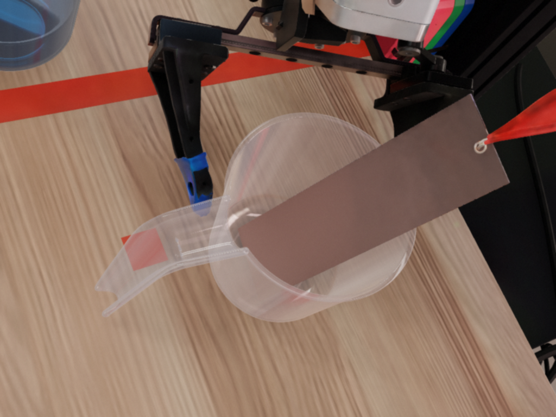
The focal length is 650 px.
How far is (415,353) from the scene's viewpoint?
1.250 feet

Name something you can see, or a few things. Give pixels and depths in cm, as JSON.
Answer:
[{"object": "thin rectangular slab", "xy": [378, 213], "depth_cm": 31.4}]

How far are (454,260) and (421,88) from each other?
0.130 metres

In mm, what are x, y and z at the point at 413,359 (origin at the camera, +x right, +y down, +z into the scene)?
(79, 87, 379)

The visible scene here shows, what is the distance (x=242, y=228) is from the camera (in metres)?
0.368

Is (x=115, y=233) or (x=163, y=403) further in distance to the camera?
(x=115, y=233)

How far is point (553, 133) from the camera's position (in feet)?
2.708

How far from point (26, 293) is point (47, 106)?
11.0 centimetres

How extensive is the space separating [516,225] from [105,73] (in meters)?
0.526

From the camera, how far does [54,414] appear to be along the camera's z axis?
1.006 ft

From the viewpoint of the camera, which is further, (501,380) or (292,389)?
(501,380)

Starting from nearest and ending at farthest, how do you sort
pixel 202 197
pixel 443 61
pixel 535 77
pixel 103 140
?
pixel 202 197 < pixel 443 61 < pixel 103 140 < pixel 535 77

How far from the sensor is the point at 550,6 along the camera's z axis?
1.423ft

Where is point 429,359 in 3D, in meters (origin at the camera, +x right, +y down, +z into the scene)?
(0.089, 0.088, 0.382)

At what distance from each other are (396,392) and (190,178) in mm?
167

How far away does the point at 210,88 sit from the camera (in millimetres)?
410

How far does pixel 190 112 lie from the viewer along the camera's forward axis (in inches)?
12.07

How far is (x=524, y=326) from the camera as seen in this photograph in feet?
2.271
